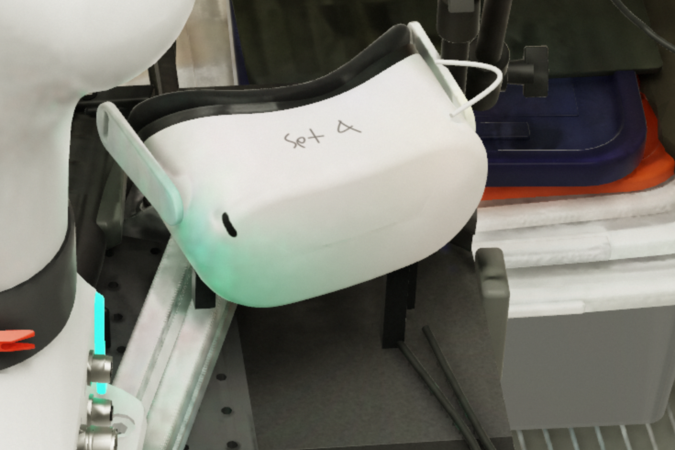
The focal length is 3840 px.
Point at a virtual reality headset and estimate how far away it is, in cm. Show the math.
Location: (372, 179)
Edges: (158, 213), (475, 128)
Apparent span = sqrt((475 - 158)^2 + (213 - 128)^2) = 328 px
Real span: about 17.0 cm
Depth = focal length * real span / apparent span = 3840 * 17.0 / 328 = 199.0 cm
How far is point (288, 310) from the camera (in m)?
2.12
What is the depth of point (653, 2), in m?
3.00
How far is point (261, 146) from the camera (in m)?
1.97
